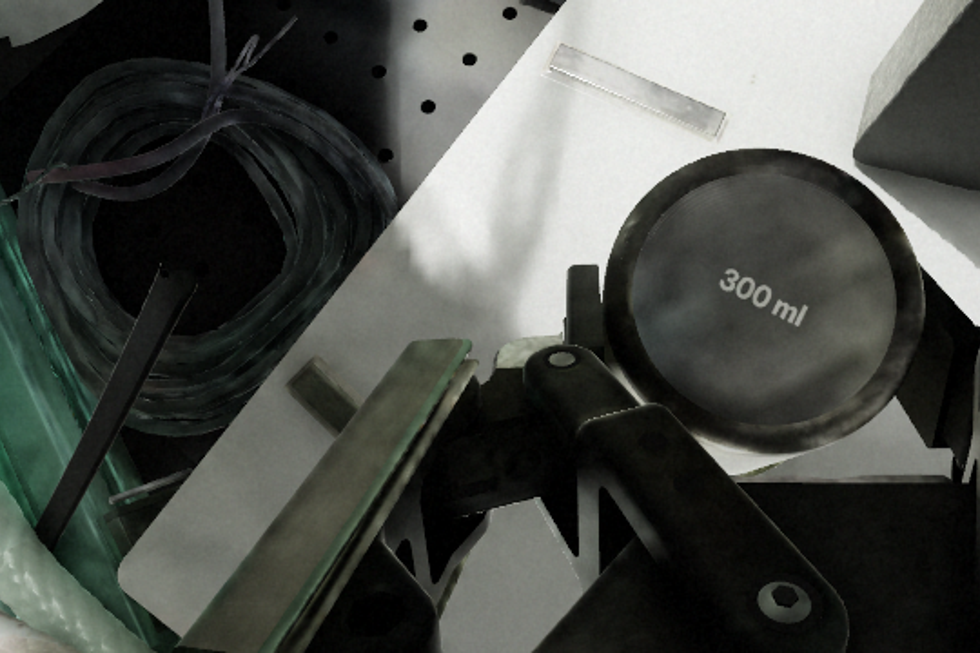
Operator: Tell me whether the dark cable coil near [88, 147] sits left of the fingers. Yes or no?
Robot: yes
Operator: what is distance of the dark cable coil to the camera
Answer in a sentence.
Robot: From the lens, the dark cable coil is about 30.3 centimeters away.
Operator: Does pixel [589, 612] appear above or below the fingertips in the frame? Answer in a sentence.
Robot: Pixel [589, 612] appears below the fingertips in the frame.
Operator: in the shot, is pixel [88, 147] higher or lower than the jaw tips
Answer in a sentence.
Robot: In the shot, pixel [88, 147] appears higher than the jaw tips.
